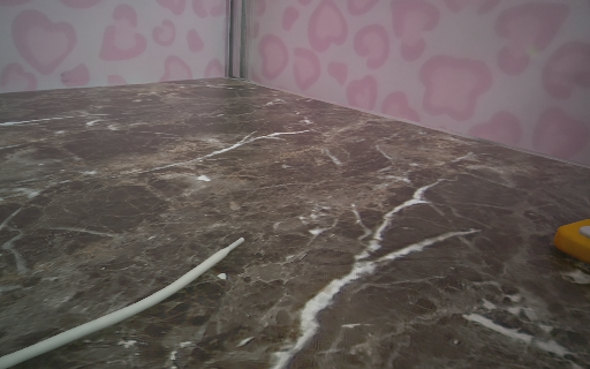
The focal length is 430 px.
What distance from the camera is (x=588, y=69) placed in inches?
17.24

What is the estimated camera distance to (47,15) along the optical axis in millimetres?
537

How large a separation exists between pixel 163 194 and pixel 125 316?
0.119m

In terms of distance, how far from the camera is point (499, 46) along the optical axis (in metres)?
0.489

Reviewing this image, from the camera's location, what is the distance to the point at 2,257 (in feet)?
0.650

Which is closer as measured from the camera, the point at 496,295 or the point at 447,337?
the point at 447,337

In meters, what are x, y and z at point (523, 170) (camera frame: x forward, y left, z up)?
(0.378, -0.199, 0.013)

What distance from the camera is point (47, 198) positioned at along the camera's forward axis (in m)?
0.256

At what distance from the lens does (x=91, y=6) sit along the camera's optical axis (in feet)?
1.872

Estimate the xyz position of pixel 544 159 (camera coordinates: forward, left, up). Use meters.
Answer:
(0.412, -0.237, 0.024)

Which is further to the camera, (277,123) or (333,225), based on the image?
(277,123)

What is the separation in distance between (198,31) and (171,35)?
51mm

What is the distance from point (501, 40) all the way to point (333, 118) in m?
0.206

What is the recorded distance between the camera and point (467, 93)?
1.717ft

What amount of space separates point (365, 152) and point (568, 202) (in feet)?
0.524

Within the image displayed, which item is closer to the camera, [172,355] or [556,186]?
[172,355]

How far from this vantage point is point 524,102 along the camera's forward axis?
0.483 metres
